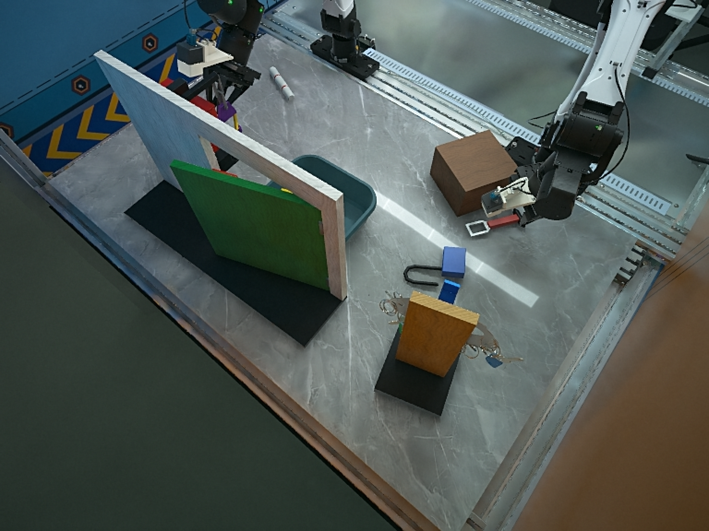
In this image, the padlock at 456,266 is behind the spot at pixel 395,474 by roughly 15.9 cm.
The image puts the wooden stand at 402,377 at a depth of 78.4 cm.
Judging by eye, the exit door at 232,217 is 75.4 cm from the camera.
From the viewpoint of this photo, the grey keyring at 487,338 is 63.7 cm away.
